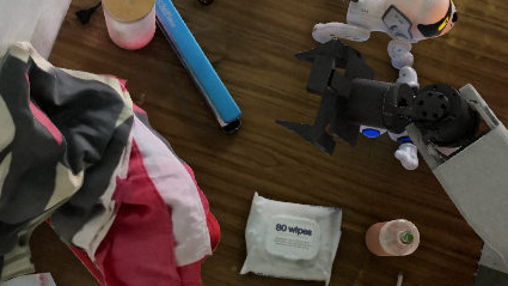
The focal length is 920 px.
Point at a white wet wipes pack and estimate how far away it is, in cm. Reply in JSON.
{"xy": [310, 235], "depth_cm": 132.0}
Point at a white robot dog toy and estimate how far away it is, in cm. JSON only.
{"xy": [405, 7], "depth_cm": 125.3}
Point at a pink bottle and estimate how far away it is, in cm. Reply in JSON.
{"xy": [378, 241], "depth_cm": 127.5}
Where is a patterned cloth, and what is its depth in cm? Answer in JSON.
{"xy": [104, 139], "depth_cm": 120.9}
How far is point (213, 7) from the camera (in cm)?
143.2
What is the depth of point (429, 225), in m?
1.369
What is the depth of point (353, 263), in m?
1.350
